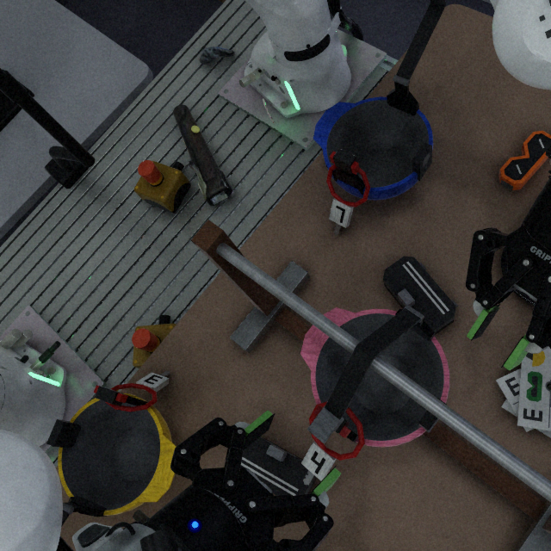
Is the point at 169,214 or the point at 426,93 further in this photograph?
the point at 169,214

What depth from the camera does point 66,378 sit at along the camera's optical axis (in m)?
1.033

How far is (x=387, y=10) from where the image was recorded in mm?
2092

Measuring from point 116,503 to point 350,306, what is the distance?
1.405 feet

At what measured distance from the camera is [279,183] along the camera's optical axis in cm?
107.4

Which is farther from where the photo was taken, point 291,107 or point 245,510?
point 291,107

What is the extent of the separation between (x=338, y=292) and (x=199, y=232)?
30.3 cm

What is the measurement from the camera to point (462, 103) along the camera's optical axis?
2.946ft

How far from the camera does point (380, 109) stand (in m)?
0.858

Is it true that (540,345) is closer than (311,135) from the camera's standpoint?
Yes

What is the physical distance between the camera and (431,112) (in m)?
0.907

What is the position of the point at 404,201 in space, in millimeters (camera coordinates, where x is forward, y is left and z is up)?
(866, -198, 113)

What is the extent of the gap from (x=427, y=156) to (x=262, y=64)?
45.1 centimetres

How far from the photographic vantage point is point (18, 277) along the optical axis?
115.0cm

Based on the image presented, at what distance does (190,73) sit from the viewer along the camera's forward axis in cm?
122.1

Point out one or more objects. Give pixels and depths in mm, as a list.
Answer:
- yellow round container (112, 482): 809 mm
- orange goggle-shaped block (537, 146): 817 mm
- blue round container (405, 133): 869 mm
- emergency stop button (159, 180): 1062 mm
- rack (533, 537): 658 mm

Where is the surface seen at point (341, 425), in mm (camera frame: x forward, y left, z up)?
(579, -68, -155)

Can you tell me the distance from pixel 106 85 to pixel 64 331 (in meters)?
0.575
